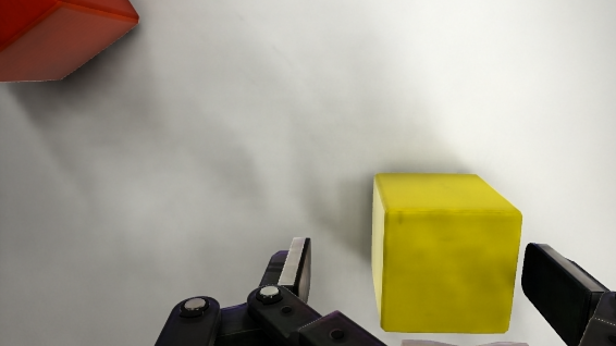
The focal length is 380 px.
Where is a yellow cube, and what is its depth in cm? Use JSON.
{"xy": [428, 262], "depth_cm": 13.8}
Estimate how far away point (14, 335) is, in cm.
20.6
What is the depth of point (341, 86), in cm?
17.2
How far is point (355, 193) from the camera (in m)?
0.184
